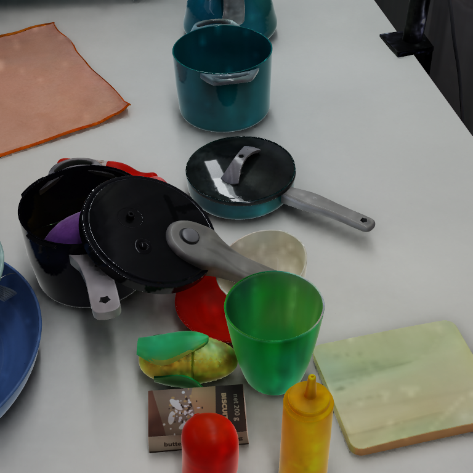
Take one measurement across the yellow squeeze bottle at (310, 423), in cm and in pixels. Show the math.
True size ≈ 3.4 cm
Edges: (282, 422), (331, 425)
Apparent size = √((331 − 282)² + (425 − 422)²) = 49 px
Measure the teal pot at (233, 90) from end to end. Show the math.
True size ≈ 10.8 cm
Edges: (174, 75), (270, 75)
Apparent size = 270 − 174 = 96 px
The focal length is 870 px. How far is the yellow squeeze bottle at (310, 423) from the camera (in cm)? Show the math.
Distance from the camera = focal length × true size / apparent size = 870 × 3.4 / 49 = 60.4 cm
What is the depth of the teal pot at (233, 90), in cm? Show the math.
Distance from the camera = focal length × true size / apparent size = 870 × 10.8 / 96 = 97.9 cm
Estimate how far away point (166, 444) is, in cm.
66.5
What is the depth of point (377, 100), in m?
1.043
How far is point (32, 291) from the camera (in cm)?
75.4
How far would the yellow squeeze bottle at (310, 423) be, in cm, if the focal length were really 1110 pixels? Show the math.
Distance from the camera = focal length × true size / apparent size = 1110 × 3.4 / 49 = 77.0 cm
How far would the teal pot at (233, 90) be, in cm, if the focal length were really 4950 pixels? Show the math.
Distance from the camera = focal length × true size / apparent size = 4950 × 10.8 / 96 = 556.9 cm
